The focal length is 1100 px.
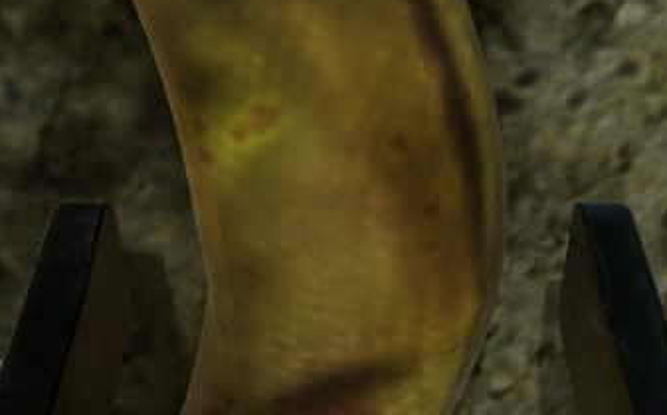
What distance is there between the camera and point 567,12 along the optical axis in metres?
0.160

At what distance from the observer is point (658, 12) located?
0.533 ft

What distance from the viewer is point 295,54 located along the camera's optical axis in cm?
11.9

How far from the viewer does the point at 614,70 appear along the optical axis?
6.51 inches

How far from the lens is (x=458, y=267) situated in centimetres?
13.4

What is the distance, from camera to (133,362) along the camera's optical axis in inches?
6.80

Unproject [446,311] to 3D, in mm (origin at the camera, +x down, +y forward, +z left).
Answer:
(13, 136, -14)

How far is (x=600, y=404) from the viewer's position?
4.88 inches

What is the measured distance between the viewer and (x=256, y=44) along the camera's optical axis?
119 mm

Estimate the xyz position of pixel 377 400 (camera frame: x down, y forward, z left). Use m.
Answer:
(0.025, 0.141, -0.006)

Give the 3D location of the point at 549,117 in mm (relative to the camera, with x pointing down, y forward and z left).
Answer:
(-14, 167, -33)

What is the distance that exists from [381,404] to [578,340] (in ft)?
0.086

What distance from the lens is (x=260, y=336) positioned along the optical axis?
13.9 cm
